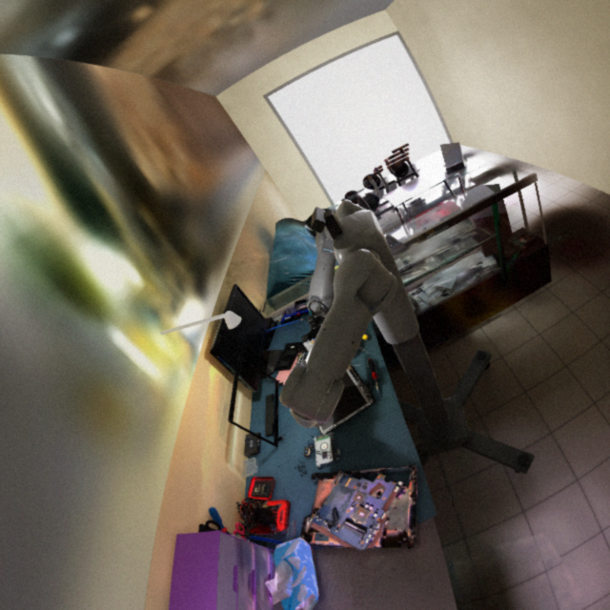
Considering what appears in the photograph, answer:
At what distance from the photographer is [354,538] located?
0.657m

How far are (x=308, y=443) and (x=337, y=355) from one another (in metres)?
0.545

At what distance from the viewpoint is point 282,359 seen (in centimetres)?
142.9

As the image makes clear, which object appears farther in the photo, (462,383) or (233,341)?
(462,383)

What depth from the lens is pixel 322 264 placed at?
1.313 metres

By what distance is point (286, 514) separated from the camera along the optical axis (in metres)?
0.818

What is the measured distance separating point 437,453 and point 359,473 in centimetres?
77.0

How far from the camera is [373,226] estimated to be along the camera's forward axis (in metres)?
0.797

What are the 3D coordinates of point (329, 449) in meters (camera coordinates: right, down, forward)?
(0.078, 0.464, 0.944)

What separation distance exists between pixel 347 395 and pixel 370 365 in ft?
0.448

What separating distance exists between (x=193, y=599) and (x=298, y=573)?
268 mm

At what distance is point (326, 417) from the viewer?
594 mm

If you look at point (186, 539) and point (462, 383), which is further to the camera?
point (462, 383)

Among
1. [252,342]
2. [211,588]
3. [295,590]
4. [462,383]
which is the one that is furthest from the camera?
[462,383]

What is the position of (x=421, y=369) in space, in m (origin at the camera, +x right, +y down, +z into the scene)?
(0.432, 0.238, 1.102)

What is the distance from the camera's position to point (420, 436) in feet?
4.698

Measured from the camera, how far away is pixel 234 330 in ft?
4.332
